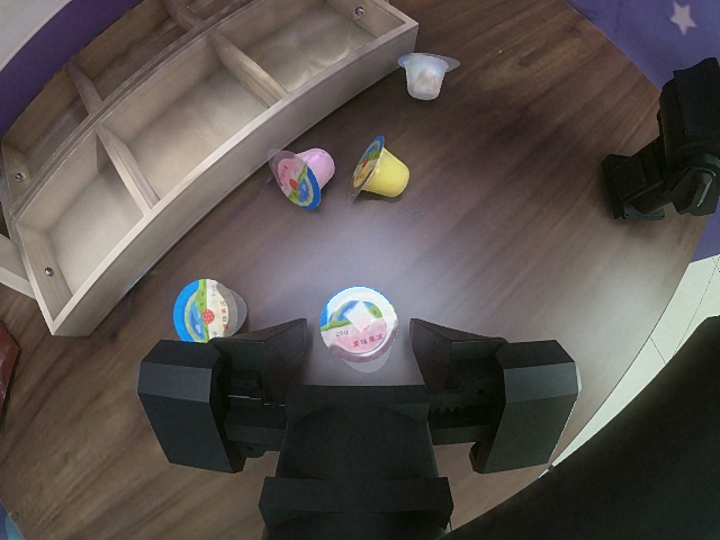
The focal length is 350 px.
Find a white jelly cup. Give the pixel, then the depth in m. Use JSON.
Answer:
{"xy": [421, 66], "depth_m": 0.257}

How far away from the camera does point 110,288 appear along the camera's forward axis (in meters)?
0.234

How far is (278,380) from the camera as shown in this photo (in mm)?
160

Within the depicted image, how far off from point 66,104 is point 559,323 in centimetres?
57.4

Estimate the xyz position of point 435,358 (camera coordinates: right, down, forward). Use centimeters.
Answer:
(3.6, 4.2, 16.3)

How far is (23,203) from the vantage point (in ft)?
0.746

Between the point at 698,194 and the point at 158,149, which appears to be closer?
the point at 698,194

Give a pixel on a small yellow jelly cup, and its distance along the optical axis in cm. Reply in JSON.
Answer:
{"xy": [392, 176], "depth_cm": 24.4}

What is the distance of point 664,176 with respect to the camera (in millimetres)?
198

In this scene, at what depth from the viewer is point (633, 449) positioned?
2.9 centimetres

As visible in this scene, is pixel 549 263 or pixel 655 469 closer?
pixel 655 469

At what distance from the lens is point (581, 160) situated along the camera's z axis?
281 mm

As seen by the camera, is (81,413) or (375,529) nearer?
(375,529)

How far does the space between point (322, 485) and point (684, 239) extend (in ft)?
1.377

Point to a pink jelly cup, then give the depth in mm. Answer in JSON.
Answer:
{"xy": [353, 329], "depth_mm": 222}

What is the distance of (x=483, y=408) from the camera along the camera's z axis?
5.35 inches

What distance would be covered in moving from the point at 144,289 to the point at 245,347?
0.178 m

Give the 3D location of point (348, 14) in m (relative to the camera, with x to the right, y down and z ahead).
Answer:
(-0.012, -0.262, 0.295)

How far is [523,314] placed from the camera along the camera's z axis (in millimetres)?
257

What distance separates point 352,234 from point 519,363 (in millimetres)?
171
